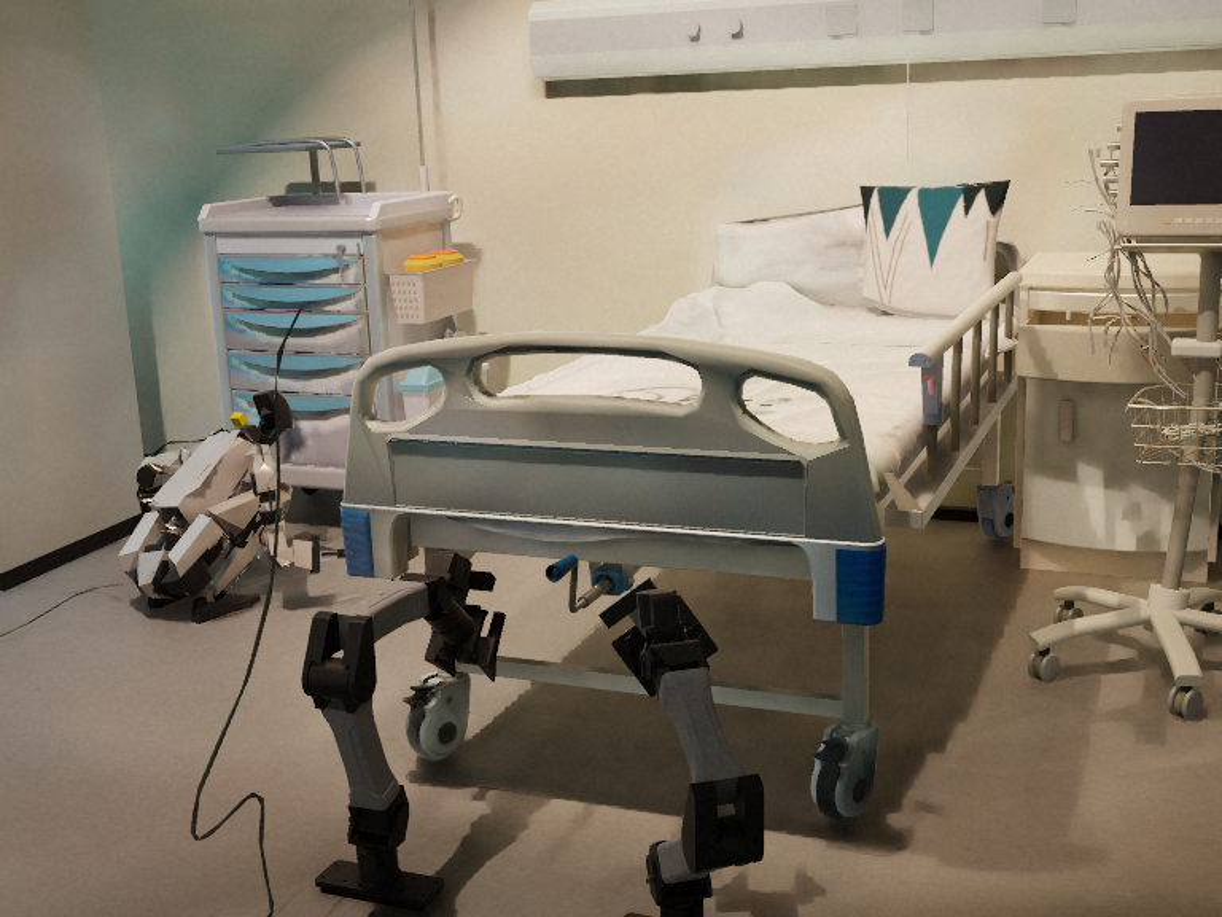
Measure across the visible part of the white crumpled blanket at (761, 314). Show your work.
Actual size ≈ 39.7 cm
Opposite edges: (667, 314), (816, 314)
Size in the image = 816 − 667 = 149 px
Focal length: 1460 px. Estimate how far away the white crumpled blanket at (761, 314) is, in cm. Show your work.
Distance = focal length × actual size ÷ size in the image = 1460 × 39.7 ÷ 149 = 389.0 cm
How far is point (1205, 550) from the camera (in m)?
3.493
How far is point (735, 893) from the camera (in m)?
2.239
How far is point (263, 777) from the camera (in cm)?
269.8
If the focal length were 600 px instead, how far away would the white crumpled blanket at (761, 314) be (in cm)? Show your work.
Distance = focal length × actual size ÷ size in the image = 600 × 39.7 ÷ 149 = 159.9 cm
